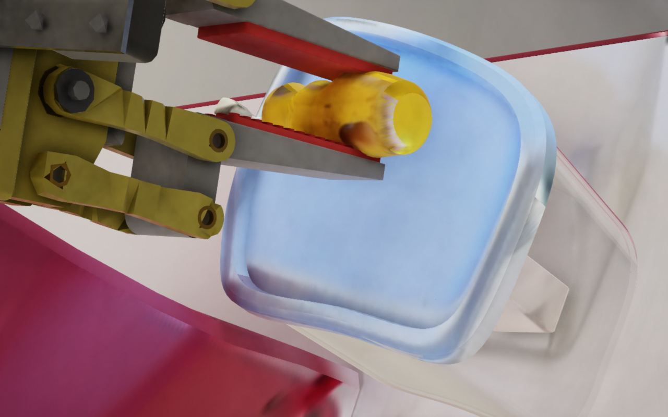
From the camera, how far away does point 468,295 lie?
390mm

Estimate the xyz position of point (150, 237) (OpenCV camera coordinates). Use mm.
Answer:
(-82, 13, 641)

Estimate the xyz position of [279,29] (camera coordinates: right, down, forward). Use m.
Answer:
(-0.015, -0.048, 0.383)

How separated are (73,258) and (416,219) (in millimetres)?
101

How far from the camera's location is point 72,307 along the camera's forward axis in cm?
41.2

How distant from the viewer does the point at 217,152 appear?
363mm

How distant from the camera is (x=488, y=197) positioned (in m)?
0.412

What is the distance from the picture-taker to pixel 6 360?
15.56 inches

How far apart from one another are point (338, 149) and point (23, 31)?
4.57 inches

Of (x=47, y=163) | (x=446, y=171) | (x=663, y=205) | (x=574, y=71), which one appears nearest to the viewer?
(x=47, y=163)

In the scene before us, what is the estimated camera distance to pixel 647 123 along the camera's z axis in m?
0.484

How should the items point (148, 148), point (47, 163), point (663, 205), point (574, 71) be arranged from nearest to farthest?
1. point (47, 163)
2. point (148, 148)
3. point (663, 205)
4. point (574, 71)

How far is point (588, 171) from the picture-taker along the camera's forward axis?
0.490 meters

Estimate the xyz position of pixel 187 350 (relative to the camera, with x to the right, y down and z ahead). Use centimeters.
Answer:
(-4.5, 4.4, 44.2)

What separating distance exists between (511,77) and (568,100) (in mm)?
95

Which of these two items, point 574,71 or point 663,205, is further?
point 574,71

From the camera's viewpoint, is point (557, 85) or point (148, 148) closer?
point (148, 148)

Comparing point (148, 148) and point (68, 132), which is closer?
point (68, 132)

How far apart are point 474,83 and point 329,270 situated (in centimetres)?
7.2

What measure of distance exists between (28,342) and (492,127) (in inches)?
5.81

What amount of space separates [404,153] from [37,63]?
0.113 meters

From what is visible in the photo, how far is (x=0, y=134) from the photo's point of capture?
31.7 cm

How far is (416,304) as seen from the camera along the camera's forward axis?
1.339 ft
